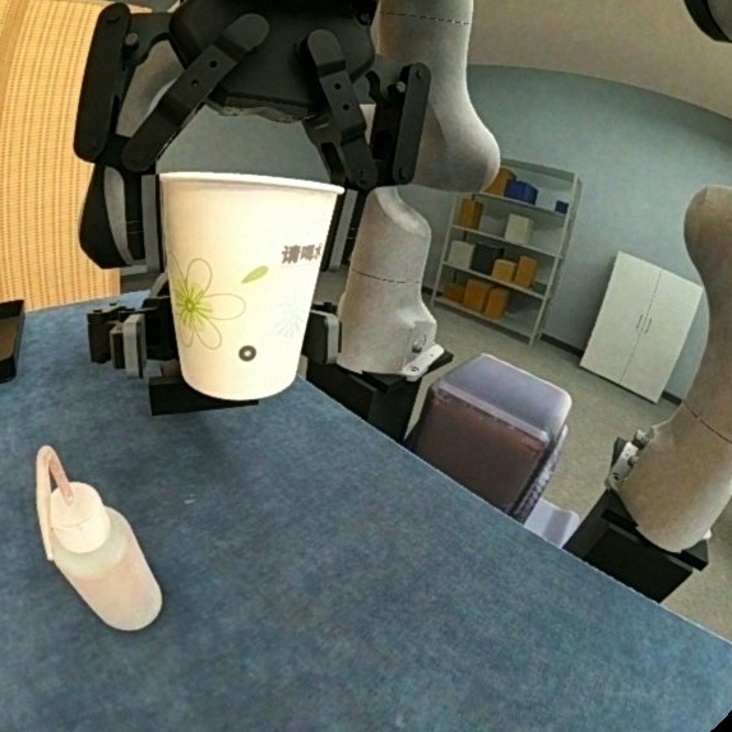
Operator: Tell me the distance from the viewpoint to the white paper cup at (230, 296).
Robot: 11.2 centimetres
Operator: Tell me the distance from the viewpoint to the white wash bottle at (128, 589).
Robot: 14.2 centimetres
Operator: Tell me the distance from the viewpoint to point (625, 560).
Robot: 30.4 centimetres
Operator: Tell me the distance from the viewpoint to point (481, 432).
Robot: 46.9 centimetres
